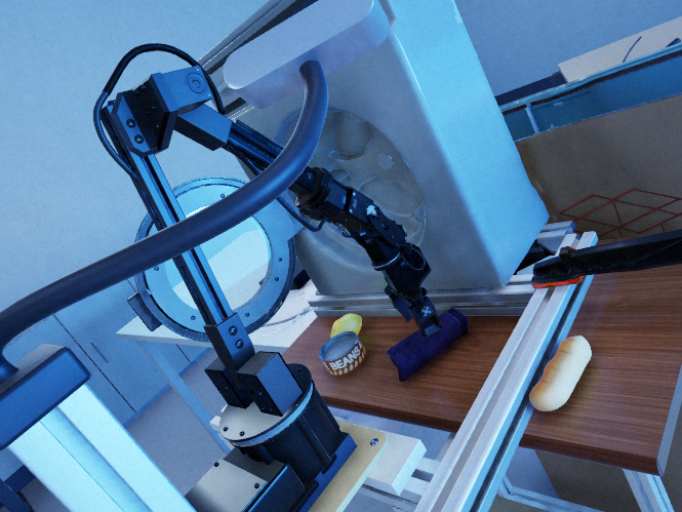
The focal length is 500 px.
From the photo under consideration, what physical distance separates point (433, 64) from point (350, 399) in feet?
1.435

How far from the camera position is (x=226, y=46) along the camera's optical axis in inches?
28.32

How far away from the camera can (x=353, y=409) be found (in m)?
0.673

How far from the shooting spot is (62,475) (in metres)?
0.226

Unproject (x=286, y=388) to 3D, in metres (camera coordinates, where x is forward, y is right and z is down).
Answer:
(0.451, -0.049, 0.118)

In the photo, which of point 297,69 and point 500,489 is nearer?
point 297,69

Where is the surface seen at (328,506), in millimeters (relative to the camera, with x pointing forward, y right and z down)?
(452, -11, 223)

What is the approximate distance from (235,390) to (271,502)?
0.339 ft

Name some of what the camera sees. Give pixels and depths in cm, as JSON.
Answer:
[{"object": "dark purple folded towel", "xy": [425, 348], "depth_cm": 64.3}, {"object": "yellow lemon", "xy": [355, 320], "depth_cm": 80.5}, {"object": "food can", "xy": [337, 370], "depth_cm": 73.5}, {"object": "bread", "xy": [555, 393], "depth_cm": 47.9}]

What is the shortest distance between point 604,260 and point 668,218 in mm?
183

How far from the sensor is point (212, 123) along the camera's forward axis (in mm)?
459

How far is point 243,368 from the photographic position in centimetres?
45.4

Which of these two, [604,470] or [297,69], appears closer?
[297,69]

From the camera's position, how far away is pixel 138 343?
1.909 metres

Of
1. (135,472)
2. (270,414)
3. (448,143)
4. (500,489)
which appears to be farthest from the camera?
(500,489)

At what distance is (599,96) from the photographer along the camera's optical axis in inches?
28.34

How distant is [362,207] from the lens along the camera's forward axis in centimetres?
58.3

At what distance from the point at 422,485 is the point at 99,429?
0.306 metres
